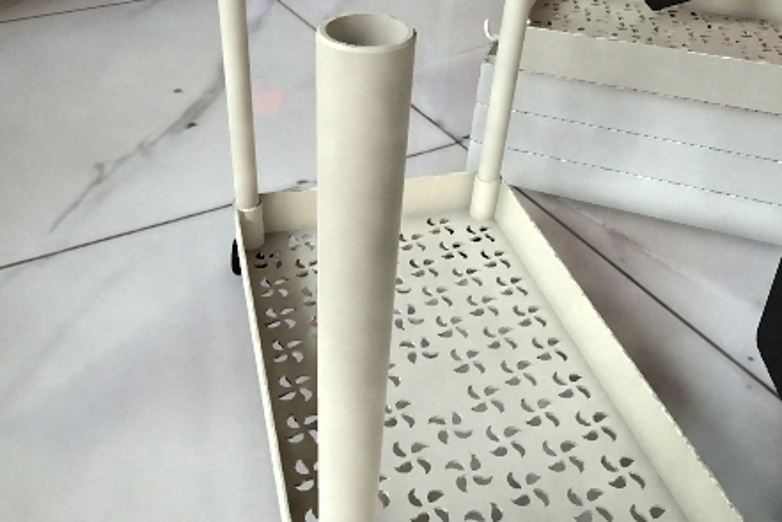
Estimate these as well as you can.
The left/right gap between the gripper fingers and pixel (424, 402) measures 5.1 centimetres right.
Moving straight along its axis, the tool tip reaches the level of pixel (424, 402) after 24.5 centimetres.
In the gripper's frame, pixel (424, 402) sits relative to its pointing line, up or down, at 22.1 centimetres down.
